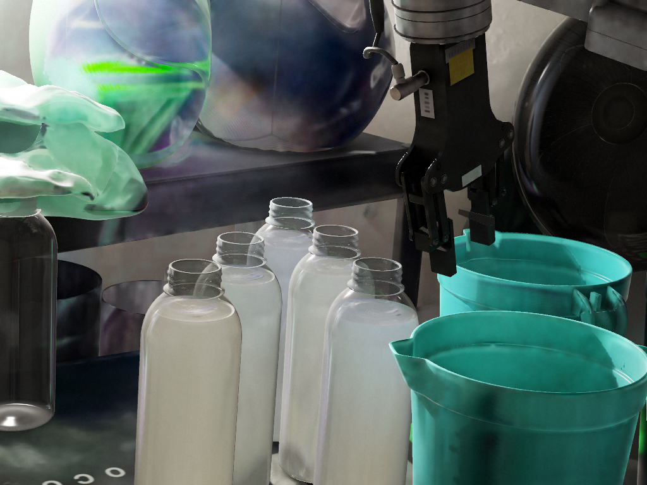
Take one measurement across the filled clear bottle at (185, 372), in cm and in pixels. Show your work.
Physical size ≈ 6.8 cm
Opposite edges: (139, 370), (239, 375)
Apparent size = sqrt((239 - 139)^2 + (375 - 370)^2) = 100 px
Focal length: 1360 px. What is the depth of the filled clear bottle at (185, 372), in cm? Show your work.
Depth = focal length * physical size / apparent size = 1360 * 6.8 / 100 = 92.5 cm
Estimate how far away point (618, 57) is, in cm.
70.7
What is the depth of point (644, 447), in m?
1.062
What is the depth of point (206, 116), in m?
1.515
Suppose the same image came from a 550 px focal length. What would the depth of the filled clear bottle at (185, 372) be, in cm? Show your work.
Depth = focal length * physical size / apparent size = 550 * 6.8 / 100 = 37.4 cm
